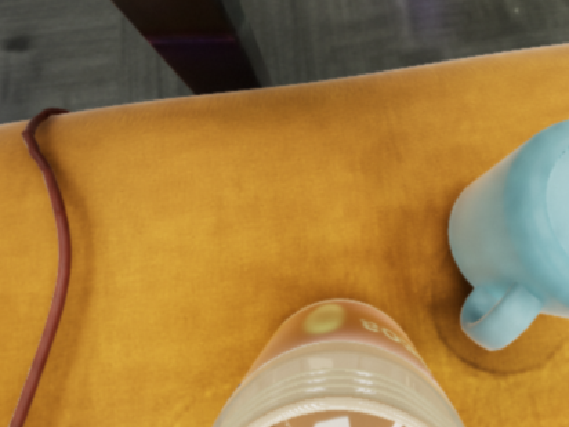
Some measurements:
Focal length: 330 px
What's the depth of the spot at x=500, y=112 in this frame? Answer in centimeters. Number only.
20

In terms of depth, which comes first from the camera: the spot at x=257, y=125 or the spot at x=321, y=242?
spot at x=321, y=242

How much distance separates the camera from the spot at x=452, y=348? Answer in centimeters. Number only.
18

Tell me the depth offset from the spot at x=415, y=342 to the spot at x=11, y=160. Answer in centimeters. Number only.
8

